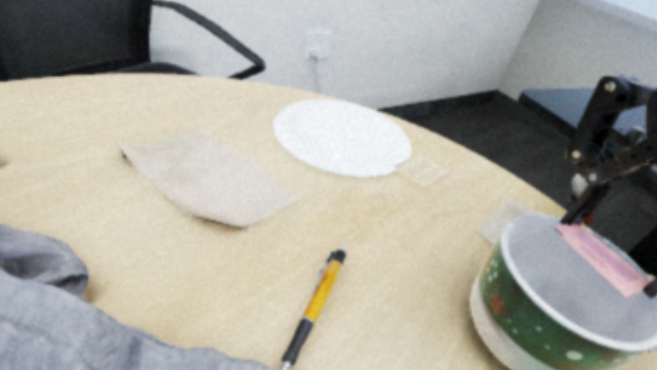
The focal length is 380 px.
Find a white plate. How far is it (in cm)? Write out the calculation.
Position in the image: (299, 132)
Endpoints: (274, 120), (410, 154)
Span in the image = sqrt((410 - 274)^2 + (154 - 120)^2) = 140 px
True span ≈ 18.5 cm
Depth = focal length * true span / span in the image = 380 * 18.5 / 140 = 50.2 cm
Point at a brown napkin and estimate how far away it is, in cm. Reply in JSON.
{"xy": [238, 204], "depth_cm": 36.9}
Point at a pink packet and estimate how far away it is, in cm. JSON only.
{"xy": [571, 233], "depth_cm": 27.3}
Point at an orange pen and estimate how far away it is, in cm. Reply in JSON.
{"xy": [318, 301], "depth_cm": 29.5}
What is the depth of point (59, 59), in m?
0.896
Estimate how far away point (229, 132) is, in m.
0.459
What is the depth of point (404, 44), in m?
1.835
